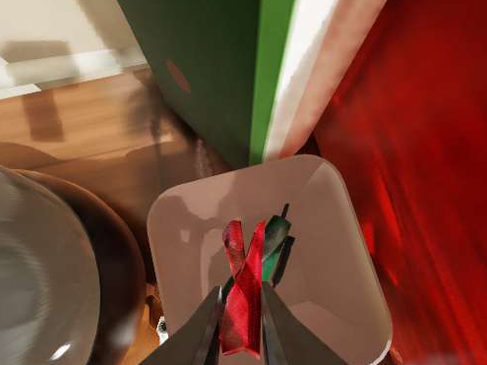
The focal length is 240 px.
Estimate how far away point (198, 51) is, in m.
0.088
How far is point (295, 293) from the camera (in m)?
0.165
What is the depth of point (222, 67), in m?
0.083
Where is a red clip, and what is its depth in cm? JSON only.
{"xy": [241, 331], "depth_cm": 10.1}
